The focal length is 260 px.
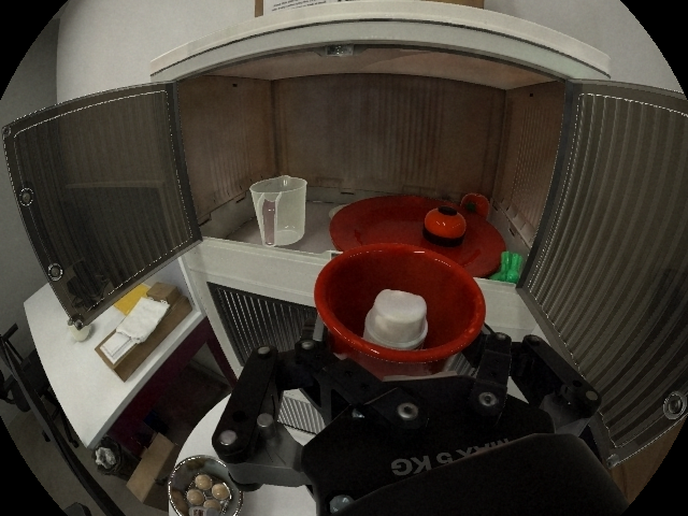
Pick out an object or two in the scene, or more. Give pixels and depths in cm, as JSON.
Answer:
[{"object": "folded cloth", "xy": [141, 325], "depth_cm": 75.4}, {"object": "orange dome", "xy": [452, 233], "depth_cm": 33.7}, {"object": "clear measuring jug", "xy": [288, 201], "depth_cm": 33.2}, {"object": "long cardboard box", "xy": [124, 358], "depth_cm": 63.4}]

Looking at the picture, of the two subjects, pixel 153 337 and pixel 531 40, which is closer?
pixel 531 40

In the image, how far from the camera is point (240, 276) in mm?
305

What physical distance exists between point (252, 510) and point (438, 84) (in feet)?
3.225

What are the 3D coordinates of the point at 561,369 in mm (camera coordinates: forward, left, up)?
(76, -92, -47)

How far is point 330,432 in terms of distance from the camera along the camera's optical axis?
0.208ft

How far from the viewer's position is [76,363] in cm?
61.5

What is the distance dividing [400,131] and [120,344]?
110.5 cm

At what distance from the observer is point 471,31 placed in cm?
11.9

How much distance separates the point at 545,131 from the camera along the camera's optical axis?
8.81 inches

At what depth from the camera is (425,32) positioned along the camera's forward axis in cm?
13.0

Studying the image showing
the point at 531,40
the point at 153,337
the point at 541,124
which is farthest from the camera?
the point at 153,337

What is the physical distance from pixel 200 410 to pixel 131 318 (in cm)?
85.3

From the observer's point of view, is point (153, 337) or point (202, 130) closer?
point (202, 130)

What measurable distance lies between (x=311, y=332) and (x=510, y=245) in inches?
13.05

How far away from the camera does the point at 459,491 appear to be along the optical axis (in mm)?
25

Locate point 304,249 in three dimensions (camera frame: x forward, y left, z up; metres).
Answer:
(0.368, 0.056, 0.011)

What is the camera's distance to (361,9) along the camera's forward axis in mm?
129
